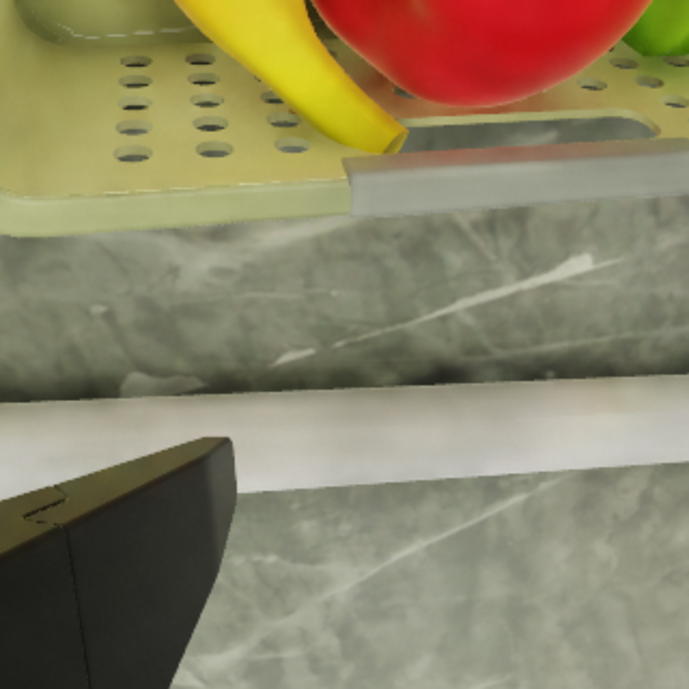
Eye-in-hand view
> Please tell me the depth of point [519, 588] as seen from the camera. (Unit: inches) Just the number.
14.6
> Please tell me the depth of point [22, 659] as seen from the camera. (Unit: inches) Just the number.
4.4
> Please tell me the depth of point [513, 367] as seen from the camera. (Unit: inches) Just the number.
13.1
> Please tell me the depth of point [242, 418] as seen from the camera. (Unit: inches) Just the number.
11.5
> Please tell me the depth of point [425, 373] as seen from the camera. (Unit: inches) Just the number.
12.9
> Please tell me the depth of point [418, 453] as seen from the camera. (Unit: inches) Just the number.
11.9
